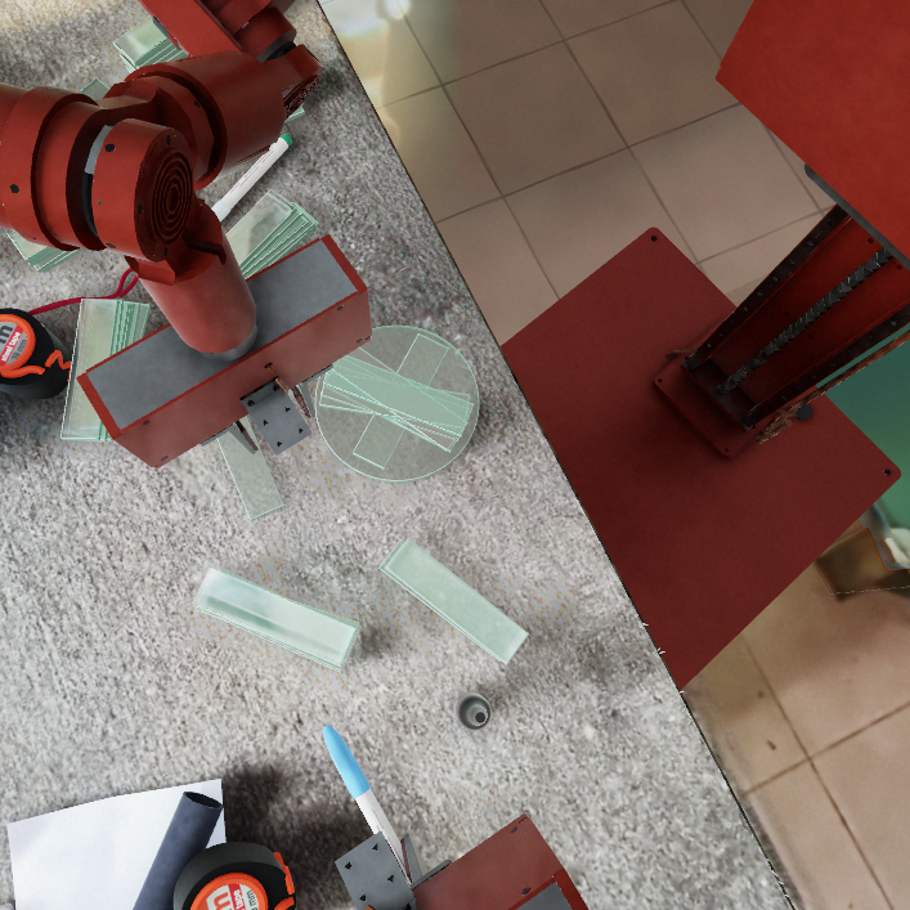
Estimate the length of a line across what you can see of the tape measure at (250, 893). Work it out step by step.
True size ≈ 8.2 cm
Endpoints: (173, 893), (296, 893)
Size in the image = 296 - 173 = 123 px
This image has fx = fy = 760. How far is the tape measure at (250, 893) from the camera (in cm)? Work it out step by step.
Distance = focal length × true size / size in the image = 760 × 8.2 / 123 = 50.7 cm
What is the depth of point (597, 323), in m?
1.241
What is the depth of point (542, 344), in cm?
122.8
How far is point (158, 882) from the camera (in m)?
0.525
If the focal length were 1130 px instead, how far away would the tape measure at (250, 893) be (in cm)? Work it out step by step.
Distance = focal length × true size / size in the image = 1130 × 8.2 / 123 = 75.3 cm
